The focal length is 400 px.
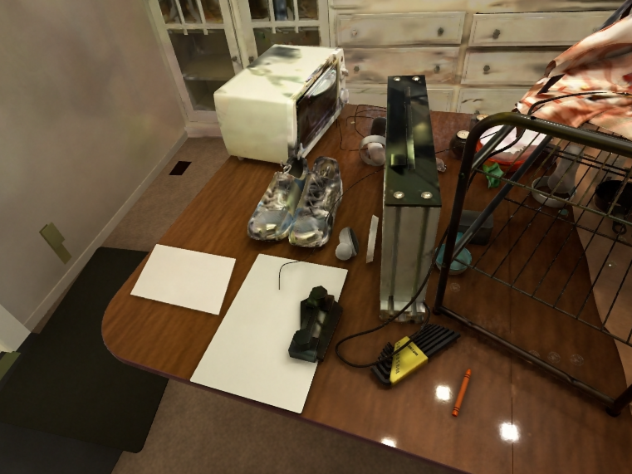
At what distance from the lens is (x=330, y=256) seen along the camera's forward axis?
2.818 feet

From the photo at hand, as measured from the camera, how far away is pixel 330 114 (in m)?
1.187

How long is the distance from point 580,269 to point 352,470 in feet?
3.001

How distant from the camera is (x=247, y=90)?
1010mm

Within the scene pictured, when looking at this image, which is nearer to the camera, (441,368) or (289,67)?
(441,368)

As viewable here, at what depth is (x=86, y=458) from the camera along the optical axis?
133.9cm

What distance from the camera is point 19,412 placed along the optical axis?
57.99 inches

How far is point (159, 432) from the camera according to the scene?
138.5cm

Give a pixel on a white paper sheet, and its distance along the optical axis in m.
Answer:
(205, 276), 0.848 m

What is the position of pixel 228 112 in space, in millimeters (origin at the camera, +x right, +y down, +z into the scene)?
(-227, -324, 1030)

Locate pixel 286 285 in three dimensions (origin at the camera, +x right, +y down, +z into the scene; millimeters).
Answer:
(-59, 99, 805)

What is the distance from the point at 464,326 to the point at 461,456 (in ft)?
0.683

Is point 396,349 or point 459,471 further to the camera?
point 396,349

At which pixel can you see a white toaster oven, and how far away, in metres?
[253, 90], 1.008 metres

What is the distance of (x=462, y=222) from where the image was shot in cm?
82.1

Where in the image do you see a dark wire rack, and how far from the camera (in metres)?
[600,137], 0.383 metres

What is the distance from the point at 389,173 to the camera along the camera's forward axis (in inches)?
24.00

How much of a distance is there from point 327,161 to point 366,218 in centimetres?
16.7

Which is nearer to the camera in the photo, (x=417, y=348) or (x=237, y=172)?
(x=417, y=348)

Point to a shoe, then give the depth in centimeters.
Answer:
(313, 222), 85.0 centimeters

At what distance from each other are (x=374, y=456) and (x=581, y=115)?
114.4 centimetres
